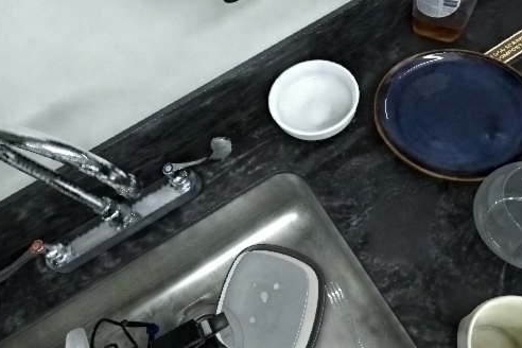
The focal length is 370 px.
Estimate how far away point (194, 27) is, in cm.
46.4
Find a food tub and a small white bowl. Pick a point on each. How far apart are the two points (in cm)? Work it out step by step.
Food tub: pixel (262, 286), depth ≈ 56.3 cm
Small white bowl: pixel (309, 116), depth ≈ 59.2 cm
Difference across the image ≈ 27.2 cm
Depth difference = 59.2 - 56.3 = 2.9 cm
Straight-line distance = √(difference across the image² + depth difference²) = √(27.2² + 2.9²) = 27.4 cm
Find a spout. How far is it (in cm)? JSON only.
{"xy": [0, 141], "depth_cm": 29.7}
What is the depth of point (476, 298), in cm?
42.8
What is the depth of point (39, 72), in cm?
40.6
